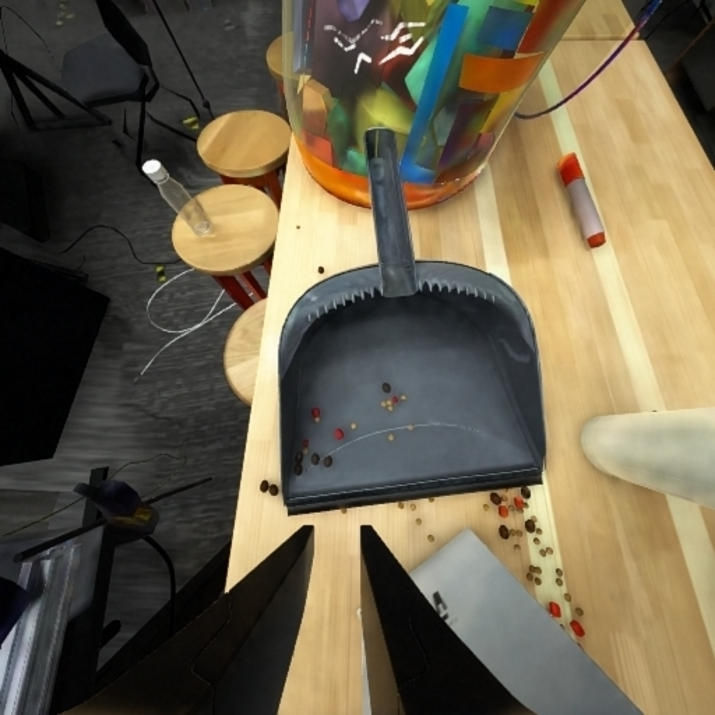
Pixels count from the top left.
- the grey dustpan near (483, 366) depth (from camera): 23 cm
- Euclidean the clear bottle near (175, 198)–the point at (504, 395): 82 cm
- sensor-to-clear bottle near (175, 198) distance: 55 cm
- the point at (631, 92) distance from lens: 34 cm
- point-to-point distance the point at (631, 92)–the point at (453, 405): 58 cm
